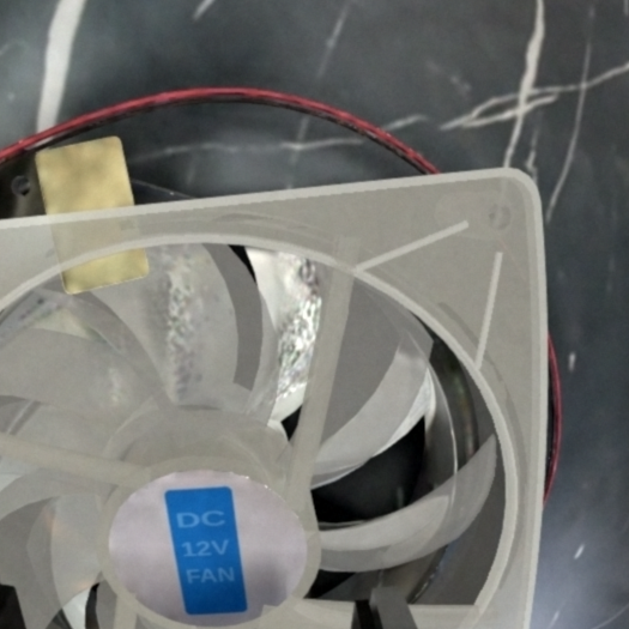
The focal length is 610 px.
I want the one farther from the camera, the grey computer fan at column 147, row 439 or point column 55, row 310. Point column 55, row 310
Please estimate how far point column 377, row 618 lies from the grey computer fan at column 147, row 439. Approx. 5.3 cm
Point column 377, row 618 is how far from the camera? Approx. 8.0 cm
Roughly how far is point column 203, row 588 from point column 177, row 566 in the actual scene? Approx. 0.7 cm
Does point column 177, row 566 or point column 16, row 597 sit farther from the camera? Point column 177, row 566
How long would a straight line from point column 225, row 561 to point column 352, row 128 be? Approx. 8.4 cm
Let me know the depth of point column 225, row 561. Approx. 10.1 cm
